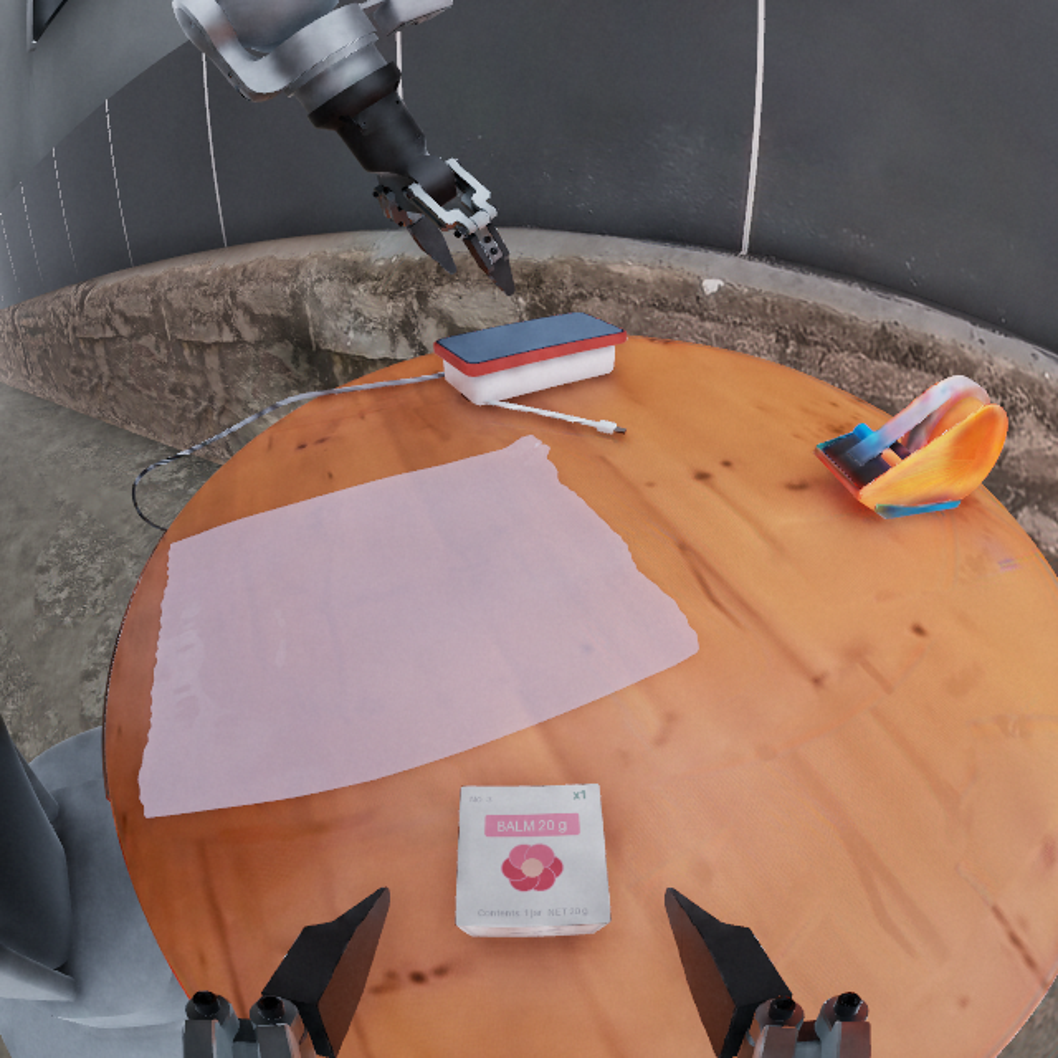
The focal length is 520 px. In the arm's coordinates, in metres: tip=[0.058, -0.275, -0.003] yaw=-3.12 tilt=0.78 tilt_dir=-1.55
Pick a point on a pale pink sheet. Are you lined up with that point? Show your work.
Pale pink sheet: at (440, 594)
Spot straight below the gripper: (527, 903)
Gap right in the picture: about -0.045 m
Gap up in the picture: about 0.148 m
Picture right, in the arm's axes = (cos(yaw), sin(yaw)) = (cos(-3.12), sin(-3.12)) = (-1.000, -0.022)
Picture up, in the arm's axes = (-sin(yaw), cos(yaw)) = (0.022, -1.000)
Move = gap right * picture right + gap up * picture up = -0.045 * (-1.000, -0.022) + 0.148 * (0.022, -1.000) = (0.048, -0.147) m
Goal = tip + move = (0.058, -0.275) + (0.048, -0.147) = (0.106, -0.422) m
Length of the move = sqrt(0.048^2 + (-0.147)^2) = 0.155 m
Lined up (within 0.02 m)? 0.155 >= 0.02, so no
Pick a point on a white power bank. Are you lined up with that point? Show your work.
White power bank: at (554, 367)
Spot straight below the gripper: (527, 903)
Gap right in the picture: about 0.021 m
Gap up in the picture: about 0.390 m
Picture right, in the arm's axes = (cos(yaw), sin(yaw)) = (cos(-3.12), sin(-3.12)) = (-1.000, -0.022)
Picture up, in the arm's axes = (-sin(yaw), cos(yaw)) = (0.022, -1.000)
Move = gap right * picture right + gap up * picture up = 0.021 * (-1.000, -0.022) + 0.390 * (0.022, -1.000) = (-0.012, -0.390) m
Goal = tip + move = (0.058, -0.275) + (-0.012, -0.390) = (0.046, -0.665) m
Length of the move = sqrt((-0.012)^2 + (-0.390)^2) = 0.390 m
Lined up (within 0.02 m)? 0.390 >= 0.02, so no
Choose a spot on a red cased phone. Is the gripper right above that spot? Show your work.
Red cased phone: at (561, 333)
Spot straight below the gripper: (527, 903)
Gap right in the picture: about 0.028 m
Gap up in the picture: about 0.421 m
Picture right, in the arm's axes = (cos(yaw), sin(yaw)) = (cos(-3.12), sin(-3.12)) = (-1.000, -0.022)
Picture up, in the arm's axes = (-sin(yaw), cos(yaw)) = (0.022, -1.000)
Move = gap right * picture right + gap up * picture up = 0.028 * (-1.000, -0.022) + 0.421 * (0.022, -1.000) = (-0.019, -0.422) m
Goal = tip + move = (0.058, -0.275) + (-0.019, -0.422) = (0.039, -0.697) m
Length of the move = sqrt((-0.019)^2 + (-0.422)^2) = 0.422 m
Lined up (within 0.02 m)? 0.422 >= 0.02, so no
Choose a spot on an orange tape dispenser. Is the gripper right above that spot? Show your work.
Orange tape dispenser: at (880, 475)
Spot straight below the gripper: (527, 903)
Gap right in the picture: about 0.237 m
Gap up in the picture: about 0.219 m
Picture right, in the arm's axes = (cos(yaw), sin(yaw)) = (cos(-3.12), sin(-3.12)) = (-1.000, -0.022)
Picture up, in the arm's axes = (-sin(yaw), cos(yaw)) = (0.022, -1.000)
Move = gap right * picture right + gap up * picture up = 0.237 * (-1.000, -0.022) + 0.219 * (0.022, -1.000) = (-0.232, -0.224) m
Goal = tip + move = (0.058, -0.275) + (-0.232, -0.224) = (-0.174, -0.499) m
Length of the move = sqrt((-0.232)^2 + (-0.224)^2) = 0.322 m
Lined up (within 0.02 m)? 0.322 >= 0.02, so no
